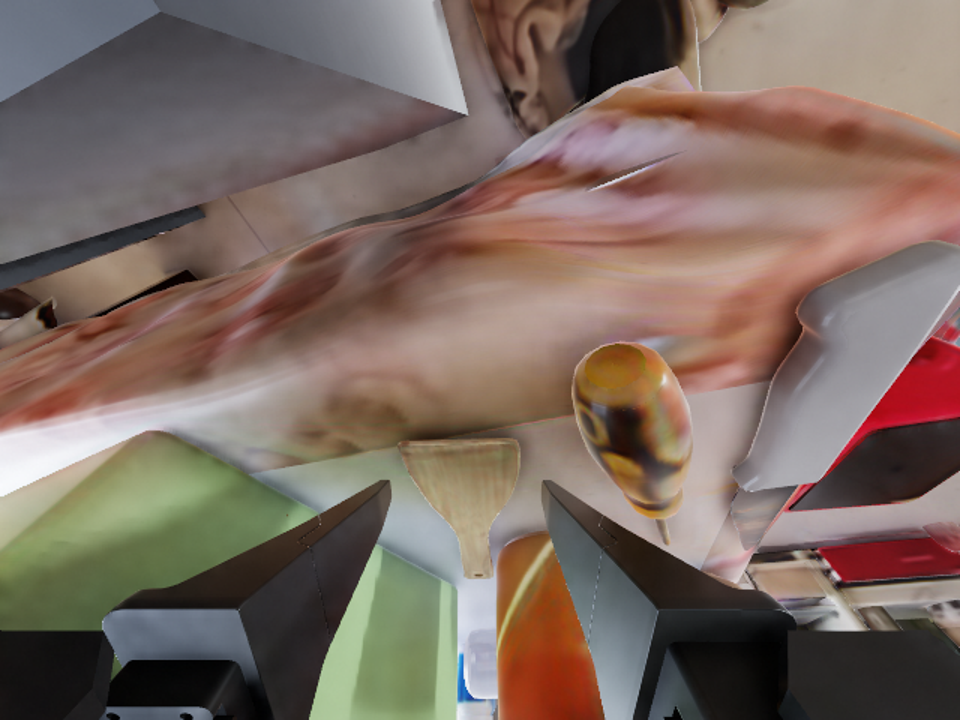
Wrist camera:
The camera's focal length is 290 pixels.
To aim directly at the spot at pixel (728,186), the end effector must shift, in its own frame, up.
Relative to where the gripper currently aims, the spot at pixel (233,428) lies 4.1 in left and 1.0 in up.
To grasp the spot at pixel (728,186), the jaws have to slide right.
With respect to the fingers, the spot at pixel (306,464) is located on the left.
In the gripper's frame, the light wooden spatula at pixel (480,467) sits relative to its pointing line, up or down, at 0.2 in up.
